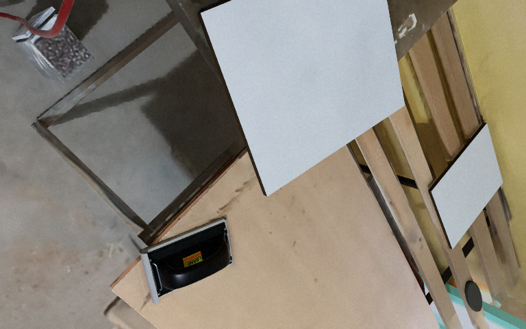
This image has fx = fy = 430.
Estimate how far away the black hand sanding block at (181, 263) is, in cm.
82.2
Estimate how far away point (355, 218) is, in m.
1.075
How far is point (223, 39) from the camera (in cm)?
50.3
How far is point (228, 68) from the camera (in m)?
0.515
